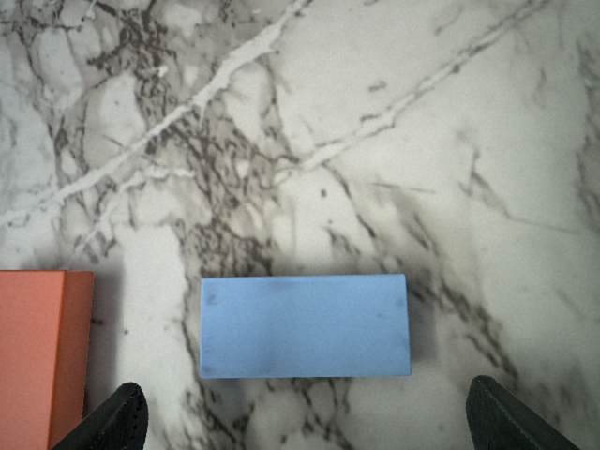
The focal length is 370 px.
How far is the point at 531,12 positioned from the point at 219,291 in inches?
5.80

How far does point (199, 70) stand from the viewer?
0.135 metres

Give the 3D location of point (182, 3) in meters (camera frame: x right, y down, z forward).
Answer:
(-0.045, -0.084, 0.140)

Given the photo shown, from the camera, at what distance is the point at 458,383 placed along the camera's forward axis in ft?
0.381

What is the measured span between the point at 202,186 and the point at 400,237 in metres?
0.070

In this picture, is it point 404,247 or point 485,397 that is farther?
point 404,247

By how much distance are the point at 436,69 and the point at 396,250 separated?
0.220ft

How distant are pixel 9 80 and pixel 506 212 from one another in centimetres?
18.5

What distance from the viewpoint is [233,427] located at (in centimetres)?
11.6

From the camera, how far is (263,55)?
13.5cm

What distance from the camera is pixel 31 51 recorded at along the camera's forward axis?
13.9 cm

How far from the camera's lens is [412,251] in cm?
12.3

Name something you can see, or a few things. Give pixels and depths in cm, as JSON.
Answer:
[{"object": "light blue block", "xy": [351, 337], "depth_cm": 10.5}]

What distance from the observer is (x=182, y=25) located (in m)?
0.138

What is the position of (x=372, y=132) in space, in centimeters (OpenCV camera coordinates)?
(2.6, -3.2, 13.0)

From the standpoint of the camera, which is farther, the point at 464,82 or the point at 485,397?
the point at 464,82

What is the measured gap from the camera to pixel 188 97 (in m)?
0.134

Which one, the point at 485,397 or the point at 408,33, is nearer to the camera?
the point at 485,397
